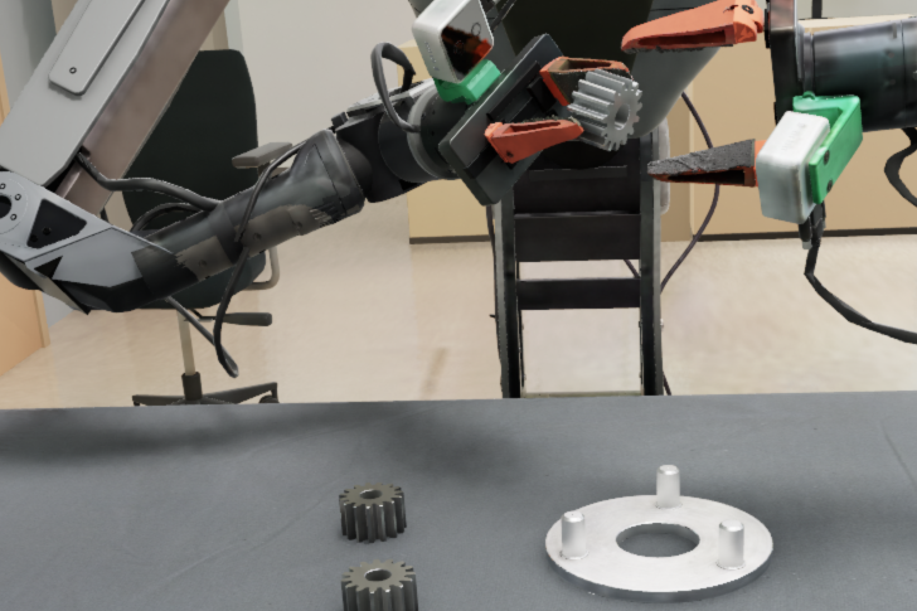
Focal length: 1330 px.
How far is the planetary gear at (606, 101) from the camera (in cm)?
76.5
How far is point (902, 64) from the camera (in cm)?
68.7
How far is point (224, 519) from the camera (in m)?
0.901
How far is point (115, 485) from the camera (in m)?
0.972
